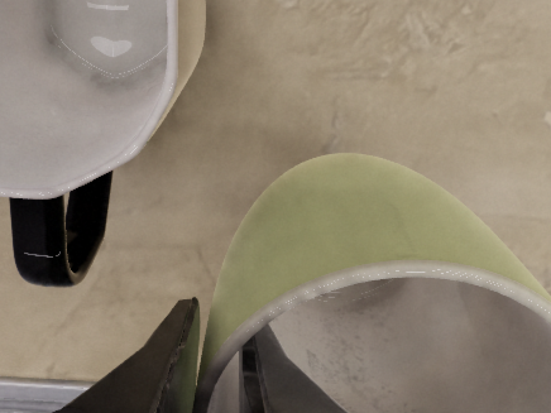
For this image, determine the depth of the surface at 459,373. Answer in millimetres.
171 millimetres
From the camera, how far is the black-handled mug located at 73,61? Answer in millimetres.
226 millimetres
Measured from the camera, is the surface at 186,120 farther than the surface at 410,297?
yes
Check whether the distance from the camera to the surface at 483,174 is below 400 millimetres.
yes
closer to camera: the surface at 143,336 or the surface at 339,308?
the surface at 339,308
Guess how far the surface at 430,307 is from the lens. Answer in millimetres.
195 millimetres
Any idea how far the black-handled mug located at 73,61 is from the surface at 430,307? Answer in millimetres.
163 millimetres
